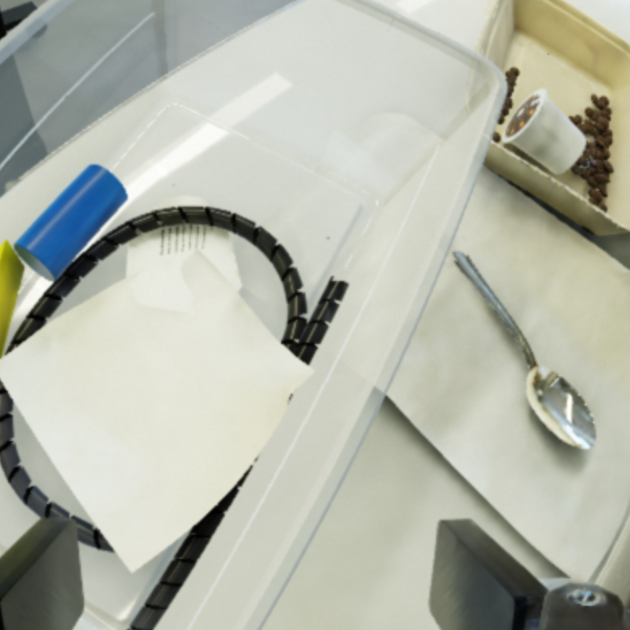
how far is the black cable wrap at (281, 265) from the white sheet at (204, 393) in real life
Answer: roughly 77 mm
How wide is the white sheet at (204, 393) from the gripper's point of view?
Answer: roughly 122 mm
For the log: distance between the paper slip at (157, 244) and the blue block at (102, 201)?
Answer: roughly 38 mm
